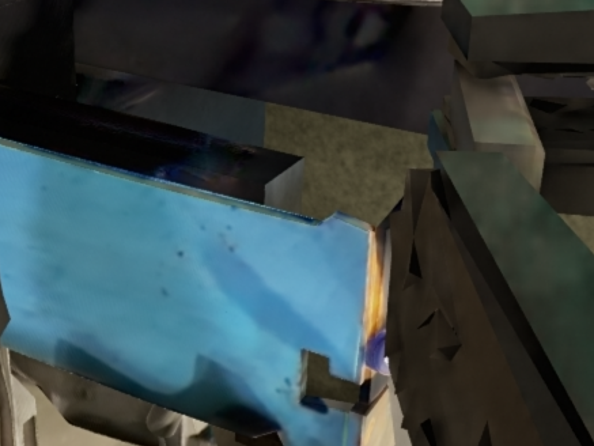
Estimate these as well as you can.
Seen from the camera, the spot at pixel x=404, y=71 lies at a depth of 4.4 feet.
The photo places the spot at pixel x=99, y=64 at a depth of 5.1 feet.
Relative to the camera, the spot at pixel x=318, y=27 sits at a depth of 4.5 feet.
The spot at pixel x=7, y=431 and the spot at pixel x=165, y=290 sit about 1.8 feet from each other.
